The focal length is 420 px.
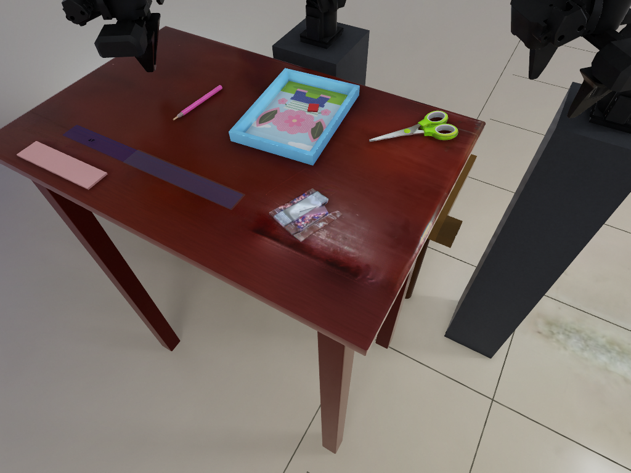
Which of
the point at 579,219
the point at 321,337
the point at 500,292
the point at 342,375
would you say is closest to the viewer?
the point at 321,337

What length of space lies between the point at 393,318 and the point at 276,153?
624 mm

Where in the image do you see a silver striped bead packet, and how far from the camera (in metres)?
(286, 214), 0.535 metres

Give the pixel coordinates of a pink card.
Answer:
[89,173]

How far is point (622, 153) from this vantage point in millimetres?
614

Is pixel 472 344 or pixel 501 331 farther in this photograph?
pixel 472 344

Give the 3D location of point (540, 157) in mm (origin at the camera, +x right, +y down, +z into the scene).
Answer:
(369, -130, 684)

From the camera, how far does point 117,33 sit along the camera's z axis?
1.860 ft

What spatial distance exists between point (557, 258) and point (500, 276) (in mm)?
140

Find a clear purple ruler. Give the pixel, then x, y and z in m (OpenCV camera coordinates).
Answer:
(140, 156), at (-0.255, -0.117, 0.611)

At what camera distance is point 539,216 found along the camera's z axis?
76.8cm

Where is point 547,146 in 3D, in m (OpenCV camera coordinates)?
(0.369, -0.144, 0.665)

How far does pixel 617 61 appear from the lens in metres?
0.376

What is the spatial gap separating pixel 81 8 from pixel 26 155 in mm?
225

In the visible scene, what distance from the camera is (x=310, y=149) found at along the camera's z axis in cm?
61.1

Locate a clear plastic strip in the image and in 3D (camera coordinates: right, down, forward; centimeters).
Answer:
(321, 225), at (0.7, -1.4, 52.7)

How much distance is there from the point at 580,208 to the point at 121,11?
78.7 cm

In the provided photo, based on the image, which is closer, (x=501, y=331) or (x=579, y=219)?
(x=579, y=219)

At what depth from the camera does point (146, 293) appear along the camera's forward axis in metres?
1.022

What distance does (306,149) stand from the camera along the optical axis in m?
0.612

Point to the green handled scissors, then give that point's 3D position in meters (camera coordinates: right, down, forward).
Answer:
(428,127), at (0.170, -0.164, 0.628)

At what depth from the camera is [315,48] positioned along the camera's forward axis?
2.603 feet
